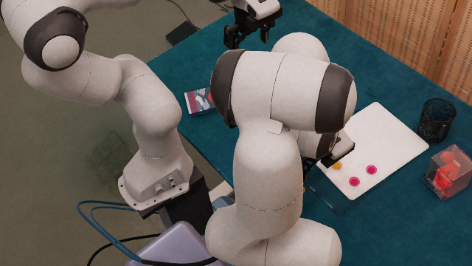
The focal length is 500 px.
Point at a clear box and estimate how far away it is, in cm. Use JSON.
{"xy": [439, 171], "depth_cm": 129.7}
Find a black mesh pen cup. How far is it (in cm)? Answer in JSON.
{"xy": [429, 134], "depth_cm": 147.2}
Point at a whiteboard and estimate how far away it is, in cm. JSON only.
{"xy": [375, 136], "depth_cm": 148.6}
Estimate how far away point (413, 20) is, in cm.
199.2
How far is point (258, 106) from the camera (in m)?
0.721
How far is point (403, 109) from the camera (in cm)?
154.1
